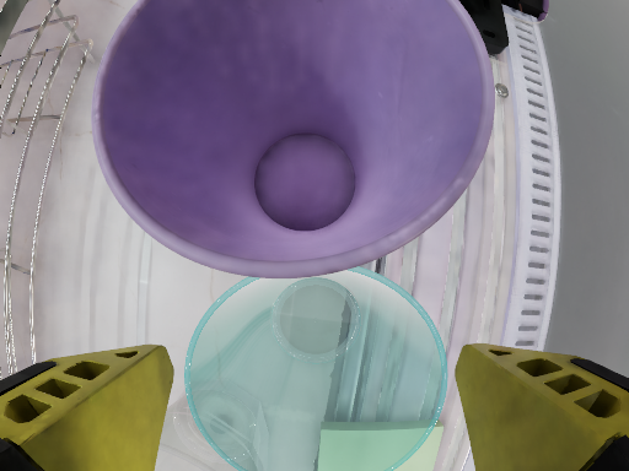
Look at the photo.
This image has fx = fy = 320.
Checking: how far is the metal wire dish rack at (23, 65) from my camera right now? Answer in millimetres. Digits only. 101
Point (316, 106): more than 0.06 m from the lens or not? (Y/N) Y.
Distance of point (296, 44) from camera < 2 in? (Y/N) N.
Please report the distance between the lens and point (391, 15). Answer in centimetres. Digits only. 7.3
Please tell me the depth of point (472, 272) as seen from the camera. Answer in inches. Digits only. 7.1
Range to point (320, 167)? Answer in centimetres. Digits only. 17.9
